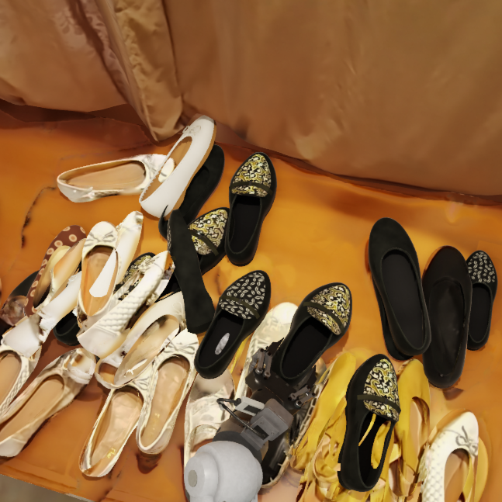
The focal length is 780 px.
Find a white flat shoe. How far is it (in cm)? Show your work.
Location: (15, 437)
Edge pixels: (26, 388), (54, 416)
Apparent size = √((54 - 26)² + (416 - 388)²) = 40 px
Real size ≈ 7.2 cm
Depth = focal length · real size / apparent size = 780 · 7.2 / 40 = 140.4 cm
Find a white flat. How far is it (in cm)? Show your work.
Location: (138, 173)
Edge pixels: (60, 190), (156, 171)
Apparent size = √((156 - 60)² + (190 - 171)²) = 98 px
Real size ≈ 19.1 cm
Depth = focal length · real size / apparent size = 780 · 19.1 / 98 = 152.0 cm
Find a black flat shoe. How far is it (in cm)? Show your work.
Location: (230, 316)
Edge pixels: (215, 311), (248, 335)
Apparent size = √((248 - 215)² + (335 - 311)²) = 41 px
Real size ≈ 7.2 cm
Depth = focal length · real size / apparent size = 780 · 7.2 / 41 = 137.0 cm
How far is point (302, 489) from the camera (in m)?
1.295
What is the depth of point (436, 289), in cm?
138.1
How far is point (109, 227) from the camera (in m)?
1.468
